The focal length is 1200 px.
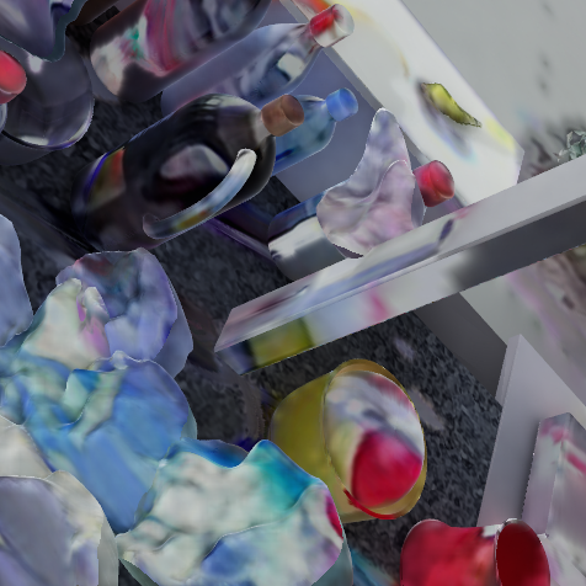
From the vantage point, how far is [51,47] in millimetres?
1056

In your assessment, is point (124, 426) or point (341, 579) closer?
point (124, 426)

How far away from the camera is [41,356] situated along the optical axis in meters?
1.008

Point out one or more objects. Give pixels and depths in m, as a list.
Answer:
- crumpled blue bag (59, 352): 1.020 m

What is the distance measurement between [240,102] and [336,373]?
12.10 inches

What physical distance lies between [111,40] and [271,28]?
158mm

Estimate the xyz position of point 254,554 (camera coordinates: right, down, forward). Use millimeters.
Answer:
(-32, 217, 1002)

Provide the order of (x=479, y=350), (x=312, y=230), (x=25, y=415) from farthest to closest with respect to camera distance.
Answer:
(x=479, y=350), (x=312, y=230), (x=25, y=415)

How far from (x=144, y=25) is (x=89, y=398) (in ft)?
1.252

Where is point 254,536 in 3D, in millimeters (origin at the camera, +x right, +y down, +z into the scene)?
(-32, 203, 1007)

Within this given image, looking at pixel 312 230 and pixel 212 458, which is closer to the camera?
pixel 212 458

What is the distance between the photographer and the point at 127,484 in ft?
3.262

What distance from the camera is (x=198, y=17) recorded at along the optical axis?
111.6cm

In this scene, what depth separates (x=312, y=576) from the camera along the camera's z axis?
1033 millimetres

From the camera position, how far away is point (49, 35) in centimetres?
105.3

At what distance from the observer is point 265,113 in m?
1.010

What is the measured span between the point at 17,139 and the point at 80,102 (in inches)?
4.13

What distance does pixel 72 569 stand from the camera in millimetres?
905
